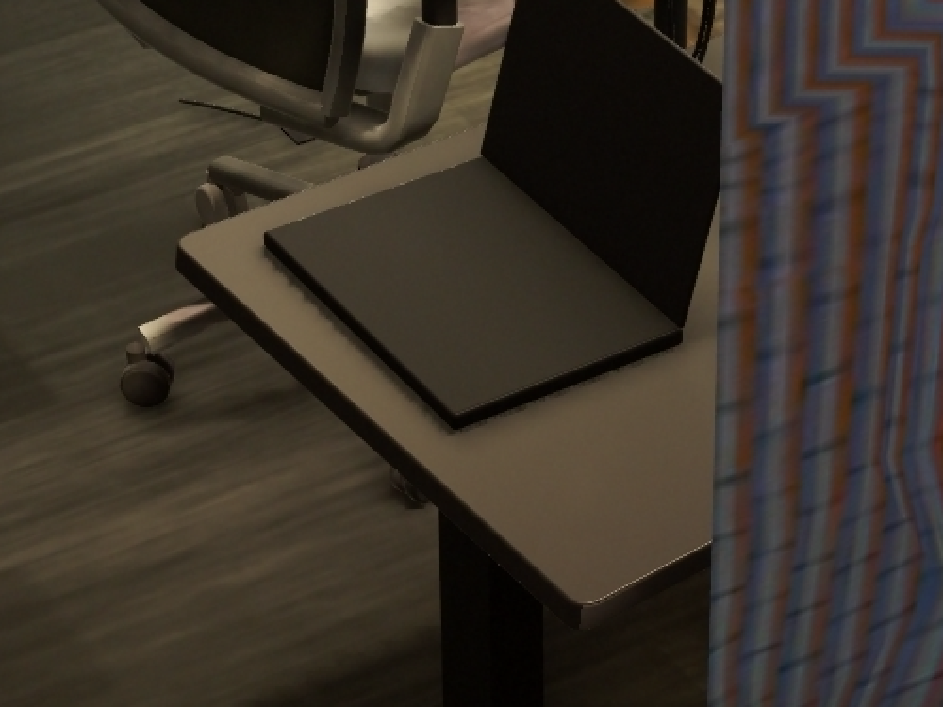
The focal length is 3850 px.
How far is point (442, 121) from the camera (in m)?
5.08
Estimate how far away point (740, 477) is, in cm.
237.2
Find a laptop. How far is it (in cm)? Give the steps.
Location: (606, 264)
Edges: (396, 373), (684, 51)
Size in the image = sqrt((684 - 396)^2 + (373 - 51)^2) = 432 px
Real size ≈ 38.0 cm
Distance from the camera = focal length * real size / size in the image = 3850 * 38.0 / 432 = 338.7 cm
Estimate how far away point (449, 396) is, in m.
3.34
